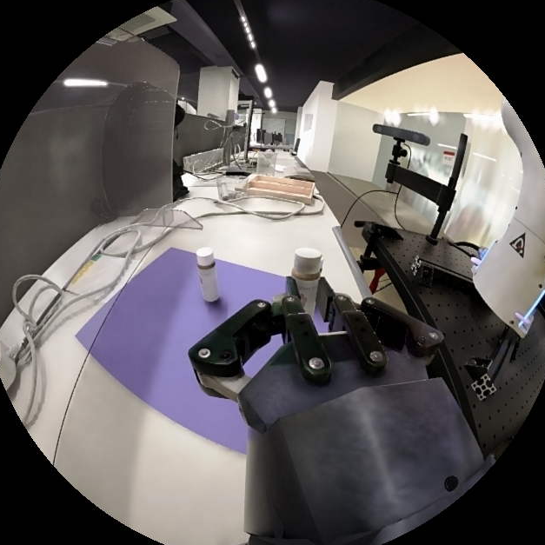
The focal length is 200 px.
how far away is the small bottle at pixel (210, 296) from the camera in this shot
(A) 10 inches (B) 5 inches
(A)
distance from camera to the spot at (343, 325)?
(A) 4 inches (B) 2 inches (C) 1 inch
(A)
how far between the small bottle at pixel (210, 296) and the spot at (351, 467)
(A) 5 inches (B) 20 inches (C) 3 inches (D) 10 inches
(D)
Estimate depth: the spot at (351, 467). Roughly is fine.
1 inch
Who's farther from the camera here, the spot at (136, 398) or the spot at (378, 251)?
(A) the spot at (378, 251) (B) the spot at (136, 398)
(A)
